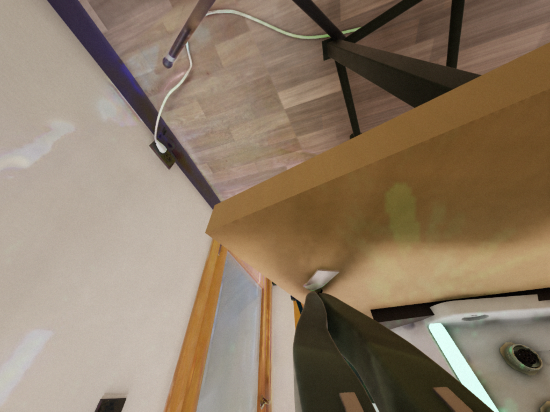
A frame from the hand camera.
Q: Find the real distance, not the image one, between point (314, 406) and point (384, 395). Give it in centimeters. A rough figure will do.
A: 3 centimetres
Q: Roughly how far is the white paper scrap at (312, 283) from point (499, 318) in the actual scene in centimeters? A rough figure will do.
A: 15 centimetres
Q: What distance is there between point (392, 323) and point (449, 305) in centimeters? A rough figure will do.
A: 5 centimetres
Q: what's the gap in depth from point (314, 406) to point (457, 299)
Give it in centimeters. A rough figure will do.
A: 10 centimetres
